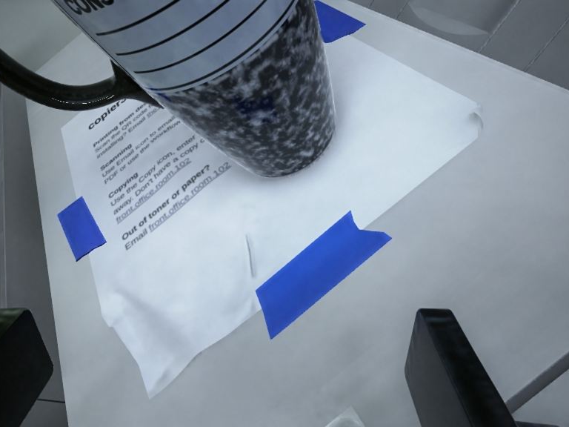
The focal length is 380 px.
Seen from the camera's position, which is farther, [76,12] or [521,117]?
[521,117]

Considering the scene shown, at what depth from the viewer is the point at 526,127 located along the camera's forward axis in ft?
0.528

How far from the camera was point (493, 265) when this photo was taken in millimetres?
140

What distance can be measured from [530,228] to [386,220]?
0.173 feet

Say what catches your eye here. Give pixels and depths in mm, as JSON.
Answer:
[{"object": "white printed paper sheet", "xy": [267, 245], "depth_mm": 186}]

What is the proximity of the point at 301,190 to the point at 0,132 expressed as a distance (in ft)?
1.110

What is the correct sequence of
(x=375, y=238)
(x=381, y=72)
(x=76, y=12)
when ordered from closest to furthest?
(x=76, y=12), (x=375, y=238), (x=381, y=72)

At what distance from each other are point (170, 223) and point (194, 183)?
2.8 cm

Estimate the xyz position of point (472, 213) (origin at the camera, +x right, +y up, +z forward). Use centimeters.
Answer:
(7.5, 0.0, 15.2)

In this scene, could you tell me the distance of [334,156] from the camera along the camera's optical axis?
196mm

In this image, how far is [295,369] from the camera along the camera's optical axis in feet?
0.496

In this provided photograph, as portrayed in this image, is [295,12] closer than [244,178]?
Yes

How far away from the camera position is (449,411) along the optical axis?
68 millimetres

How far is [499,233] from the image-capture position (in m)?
0.145

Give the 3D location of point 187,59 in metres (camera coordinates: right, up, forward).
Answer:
(-0.032, 0.051, 0.126)

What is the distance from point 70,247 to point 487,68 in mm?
267

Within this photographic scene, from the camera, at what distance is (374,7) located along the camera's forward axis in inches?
14.23

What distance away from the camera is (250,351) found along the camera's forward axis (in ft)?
0.534
